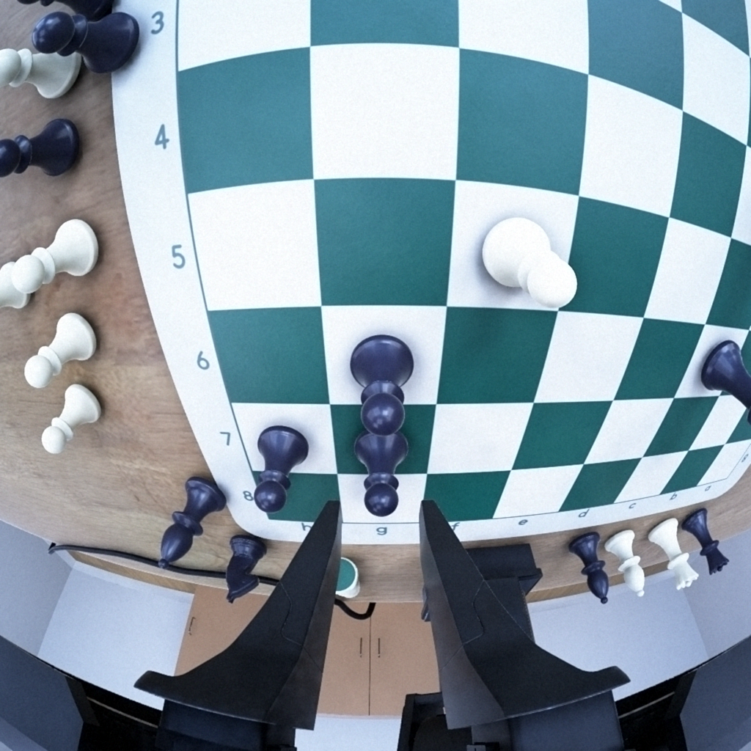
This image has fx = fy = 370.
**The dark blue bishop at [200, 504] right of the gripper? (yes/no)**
no

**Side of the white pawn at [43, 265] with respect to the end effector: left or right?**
left

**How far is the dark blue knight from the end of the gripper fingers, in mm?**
116

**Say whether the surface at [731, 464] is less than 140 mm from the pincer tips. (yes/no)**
no

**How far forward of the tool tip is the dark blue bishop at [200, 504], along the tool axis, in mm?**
21

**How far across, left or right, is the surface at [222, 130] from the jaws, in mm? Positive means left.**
44

